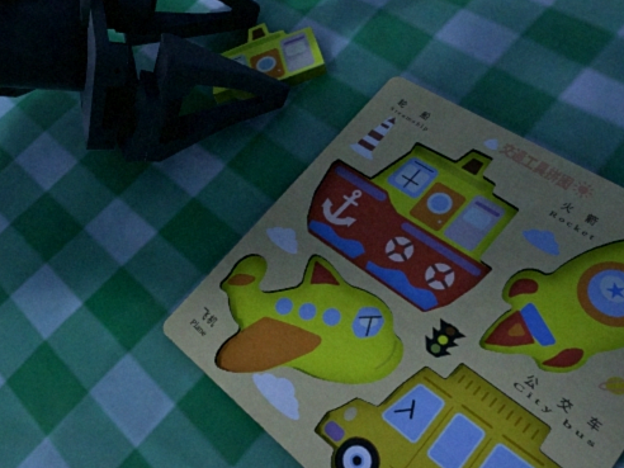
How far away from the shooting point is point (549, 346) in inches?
9.37

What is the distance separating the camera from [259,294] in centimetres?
27.5

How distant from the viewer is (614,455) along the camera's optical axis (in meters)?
0.214

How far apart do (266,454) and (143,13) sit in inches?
8.09

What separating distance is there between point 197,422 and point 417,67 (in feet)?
0.696

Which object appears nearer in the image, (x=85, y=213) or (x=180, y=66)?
(x=180, y=66)

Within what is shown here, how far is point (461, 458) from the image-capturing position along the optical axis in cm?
22.6

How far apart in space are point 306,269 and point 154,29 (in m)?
0.177

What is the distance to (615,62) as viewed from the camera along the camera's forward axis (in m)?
0.297

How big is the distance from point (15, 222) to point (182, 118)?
113 mm

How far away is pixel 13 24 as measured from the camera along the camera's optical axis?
0.256 metres

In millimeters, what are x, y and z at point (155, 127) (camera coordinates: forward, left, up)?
(282, 75, 51)

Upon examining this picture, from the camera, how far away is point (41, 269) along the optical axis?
31.1 centimetres

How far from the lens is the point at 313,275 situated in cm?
27.4

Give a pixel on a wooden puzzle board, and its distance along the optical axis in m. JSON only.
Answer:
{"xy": [360, 343], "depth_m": 0.255}

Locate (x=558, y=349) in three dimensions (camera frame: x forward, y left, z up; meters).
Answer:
(0.237, -0.098, -0.046)
